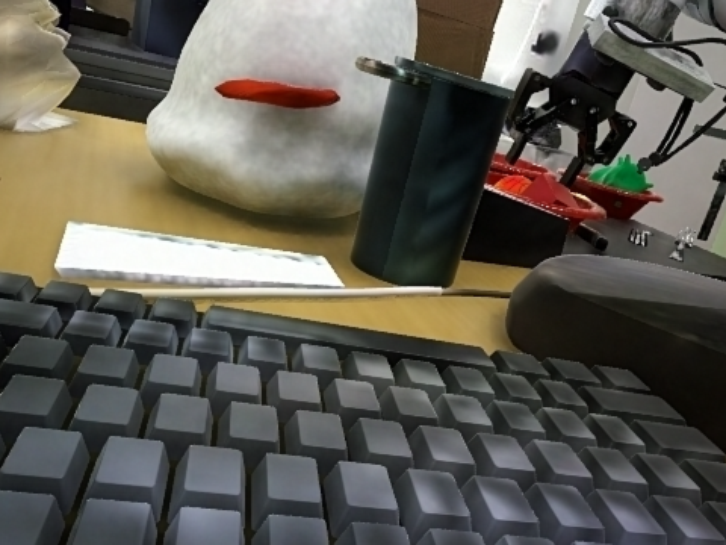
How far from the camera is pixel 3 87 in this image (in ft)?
1.730

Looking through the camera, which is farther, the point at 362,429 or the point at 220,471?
the point at 362,429

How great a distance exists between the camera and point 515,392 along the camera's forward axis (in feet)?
0.802

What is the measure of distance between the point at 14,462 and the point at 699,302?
31.8 cm

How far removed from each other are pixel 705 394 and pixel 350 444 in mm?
178

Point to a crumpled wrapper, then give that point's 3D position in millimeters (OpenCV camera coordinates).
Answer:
(12, 73), at (-272, -155, 532)

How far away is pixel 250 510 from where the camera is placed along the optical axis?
0.161m

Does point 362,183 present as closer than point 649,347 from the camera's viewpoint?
No

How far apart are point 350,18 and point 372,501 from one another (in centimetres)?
34.1

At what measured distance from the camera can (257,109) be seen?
0.428 m

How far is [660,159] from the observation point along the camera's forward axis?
27.44 inches

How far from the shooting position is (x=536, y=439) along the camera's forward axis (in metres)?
0.212

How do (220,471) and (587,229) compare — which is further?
(587,229)

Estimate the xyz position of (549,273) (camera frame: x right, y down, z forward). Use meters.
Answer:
(0.098, 0.000, 0.354)

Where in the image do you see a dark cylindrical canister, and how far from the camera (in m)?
(427, 236), 0.393 m

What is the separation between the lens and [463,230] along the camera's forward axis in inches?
16.02

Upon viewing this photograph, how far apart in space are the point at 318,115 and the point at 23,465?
1.055 ft

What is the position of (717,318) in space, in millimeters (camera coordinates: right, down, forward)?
(171, 22, 324)

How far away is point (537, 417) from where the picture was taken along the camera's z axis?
9.34 inches
